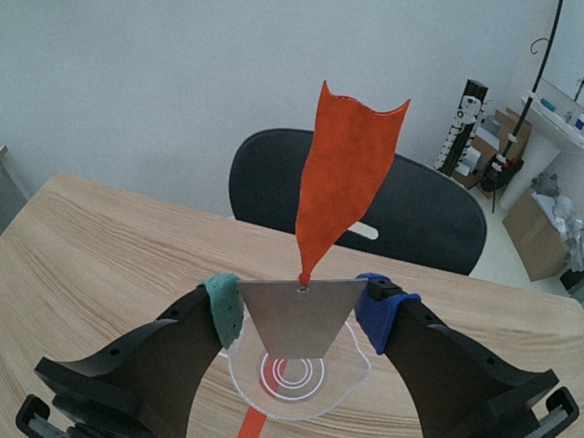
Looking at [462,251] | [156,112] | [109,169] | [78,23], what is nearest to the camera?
[462,251]

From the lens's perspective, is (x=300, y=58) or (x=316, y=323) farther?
(x=300, y=58)

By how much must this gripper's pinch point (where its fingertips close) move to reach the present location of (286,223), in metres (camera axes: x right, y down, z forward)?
(-0.014, -0.019, 0.369)

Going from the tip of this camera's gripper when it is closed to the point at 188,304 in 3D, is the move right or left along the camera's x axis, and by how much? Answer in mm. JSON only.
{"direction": "left", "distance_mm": 36}

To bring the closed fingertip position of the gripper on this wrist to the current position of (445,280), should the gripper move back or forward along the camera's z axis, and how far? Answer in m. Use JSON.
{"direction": "forward", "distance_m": 0.187}

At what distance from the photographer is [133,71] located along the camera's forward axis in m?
0.65

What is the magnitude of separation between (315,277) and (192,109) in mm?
817

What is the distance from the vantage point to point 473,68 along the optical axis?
3.353 ft

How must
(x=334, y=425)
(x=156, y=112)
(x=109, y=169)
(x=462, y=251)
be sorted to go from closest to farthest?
(x=334, y=425) < (x=462, y=251) < (x=156, y=112) < (x=109, y=169)

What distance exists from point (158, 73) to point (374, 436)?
1.02 meters

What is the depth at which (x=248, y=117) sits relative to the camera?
3.095 feet

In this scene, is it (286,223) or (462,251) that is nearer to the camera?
(462,251)

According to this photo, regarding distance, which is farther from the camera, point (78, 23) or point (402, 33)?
point (402, 33)

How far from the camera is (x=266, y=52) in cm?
76.9

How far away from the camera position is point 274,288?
0.274ft

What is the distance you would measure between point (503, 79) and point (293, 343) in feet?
6.47

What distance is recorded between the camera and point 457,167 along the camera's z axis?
132.3 cm

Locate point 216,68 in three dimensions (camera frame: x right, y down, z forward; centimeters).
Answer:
(-25.8, -51.5, 75.8)

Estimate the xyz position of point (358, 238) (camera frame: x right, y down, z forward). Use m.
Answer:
(0.116, 0.034, 0.443)

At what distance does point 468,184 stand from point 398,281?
1633mm

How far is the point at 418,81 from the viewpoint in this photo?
1.02m

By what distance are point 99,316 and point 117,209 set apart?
0.626ft

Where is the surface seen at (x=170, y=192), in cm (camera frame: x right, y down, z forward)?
(-54.9, -12.1, 107.3)

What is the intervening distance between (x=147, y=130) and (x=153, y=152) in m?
0.11

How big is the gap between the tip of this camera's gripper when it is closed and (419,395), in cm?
6.6

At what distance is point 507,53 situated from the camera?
3.166 ft

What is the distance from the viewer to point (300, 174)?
42.8cm
